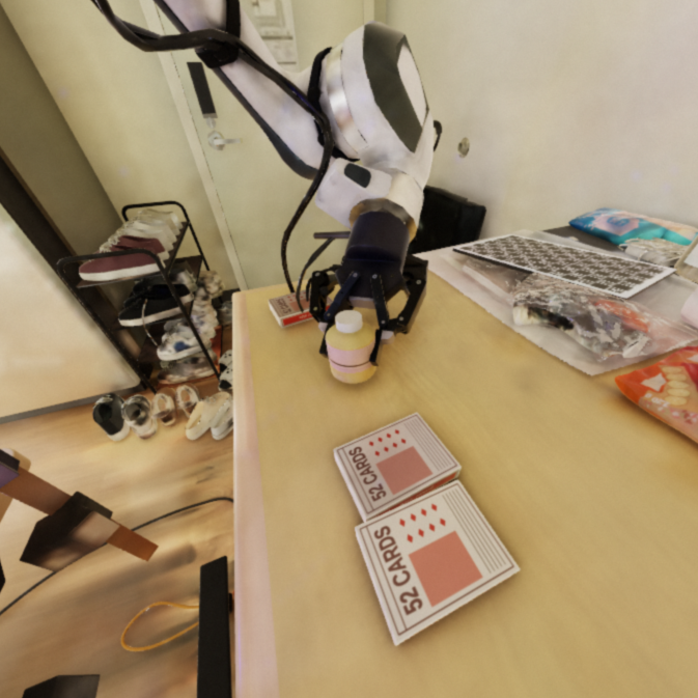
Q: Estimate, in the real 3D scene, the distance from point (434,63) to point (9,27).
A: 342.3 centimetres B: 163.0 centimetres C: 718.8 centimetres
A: B
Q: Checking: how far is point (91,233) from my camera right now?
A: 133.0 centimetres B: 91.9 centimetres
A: A
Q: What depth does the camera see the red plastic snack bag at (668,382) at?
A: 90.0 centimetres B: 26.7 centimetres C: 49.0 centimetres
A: B
